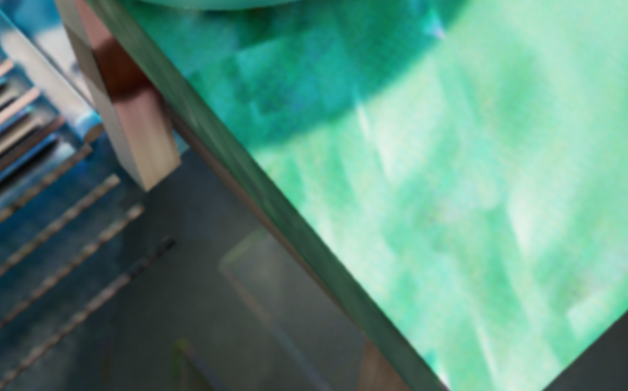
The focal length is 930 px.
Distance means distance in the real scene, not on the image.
point x=320, y=168 to point x=115, y=334 straight line = 25.8 in.
closer: point x=492, y=222 or point x=32, y=360 = Point x=492, y=222.
excess range of point x=115, y=334 relative to point x=415, y=176 = 23.8 in.
